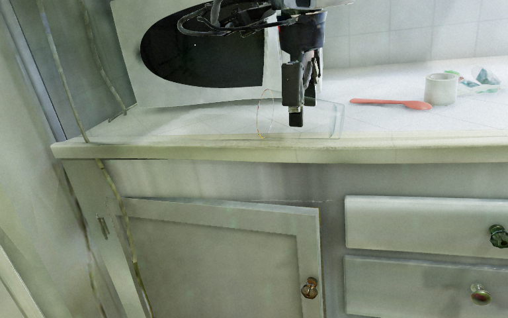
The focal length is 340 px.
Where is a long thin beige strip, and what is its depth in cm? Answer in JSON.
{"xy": [65, 87], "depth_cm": 67.3}
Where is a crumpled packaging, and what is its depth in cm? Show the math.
Pixel: (489, 85)
Edges: (473, 66), (475, 93)
Apparent size = sqrt((475 - 473)^2 + (93 - 66)^2) = 27 px
Real size: about 5.2 cm
Distance from the camera = focal length * real size / apparent size = 340 * 5.2 / 27 = 65.5 cm
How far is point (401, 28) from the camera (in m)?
0.937
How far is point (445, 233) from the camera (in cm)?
56.6
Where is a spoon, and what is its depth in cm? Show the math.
Pixel: (419, 105)
Edges: (350, 102), (431, 105)
Apparent size = sqrt((431 - 350)^2 + (105 - 102)^2) = 81 px
Real size: about 15.3 cm
Distance from the camera = focal length * real size / apparent size = 340 * 15.3 / 81 = 64.2 cm
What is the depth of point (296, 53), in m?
0.494
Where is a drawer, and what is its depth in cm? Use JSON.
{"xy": [362, 212], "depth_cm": 58.9}
